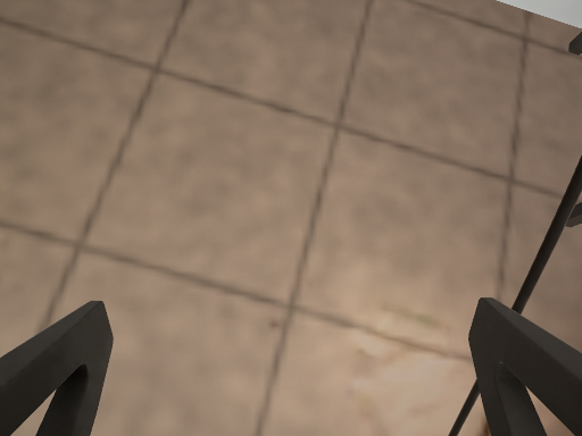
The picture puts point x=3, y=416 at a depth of 76 mm.
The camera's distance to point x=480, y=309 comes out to 110 mm.
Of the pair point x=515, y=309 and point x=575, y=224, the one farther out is point x=575, y=224.
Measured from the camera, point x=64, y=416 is 100 mm away.
